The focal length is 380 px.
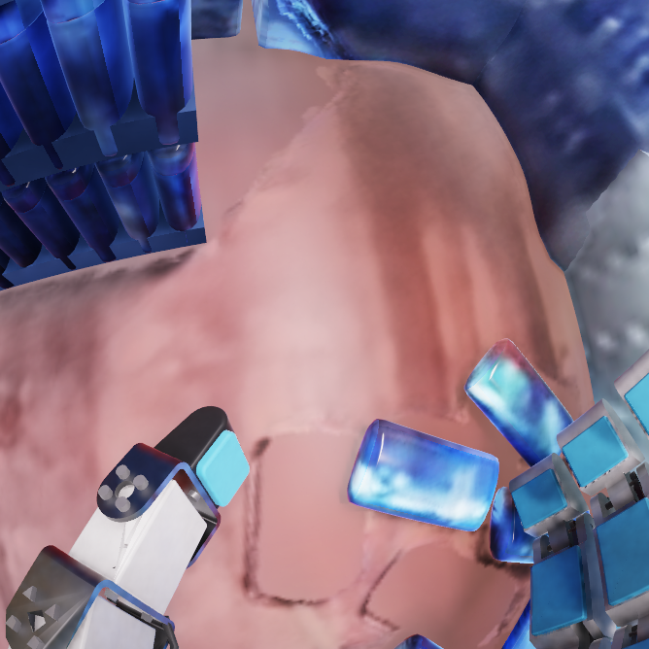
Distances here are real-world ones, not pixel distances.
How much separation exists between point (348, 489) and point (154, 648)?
0.093m

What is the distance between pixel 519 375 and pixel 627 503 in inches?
3.06

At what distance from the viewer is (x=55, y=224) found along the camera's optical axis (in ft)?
0.386

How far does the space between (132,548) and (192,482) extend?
2.8cm

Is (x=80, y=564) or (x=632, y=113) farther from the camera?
(x=632, y=113)

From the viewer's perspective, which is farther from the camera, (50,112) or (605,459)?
(605,459)

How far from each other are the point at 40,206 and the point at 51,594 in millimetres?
119

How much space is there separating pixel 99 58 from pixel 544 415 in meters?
0.212

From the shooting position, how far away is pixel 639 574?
0.224ft

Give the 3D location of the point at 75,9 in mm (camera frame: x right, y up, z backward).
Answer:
(-53, 67, -49)

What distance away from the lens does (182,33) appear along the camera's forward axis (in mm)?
70

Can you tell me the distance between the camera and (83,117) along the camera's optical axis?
8.1 centimetres

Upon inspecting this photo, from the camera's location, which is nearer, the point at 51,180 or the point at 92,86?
the point at 92,86

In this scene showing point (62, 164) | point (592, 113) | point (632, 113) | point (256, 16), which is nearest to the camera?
point (62, 164)

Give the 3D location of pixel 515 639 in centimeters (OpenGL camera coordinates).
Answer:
(9.4, -15.7, -12.8)

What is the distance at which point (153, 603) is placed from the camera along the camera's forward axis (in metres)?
0.078

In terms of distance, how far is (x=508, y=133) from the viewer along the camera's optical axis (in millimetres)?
233

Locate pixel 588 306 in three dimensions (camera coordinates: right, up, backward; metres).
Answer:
(0.155, 0.012, -0.189)

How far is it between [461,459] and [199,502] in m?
0.102

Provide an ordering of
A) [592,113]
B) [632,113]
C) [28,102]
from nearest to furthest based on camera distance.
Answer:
1. [28,102]
2. [632,113]
3. [592,113]

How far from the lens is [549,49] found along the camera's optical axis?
0.174 meters

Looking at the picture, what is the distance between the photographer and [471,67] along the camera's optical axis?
9.14 inches

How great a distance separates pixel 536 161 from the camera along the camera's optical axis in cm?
21.5
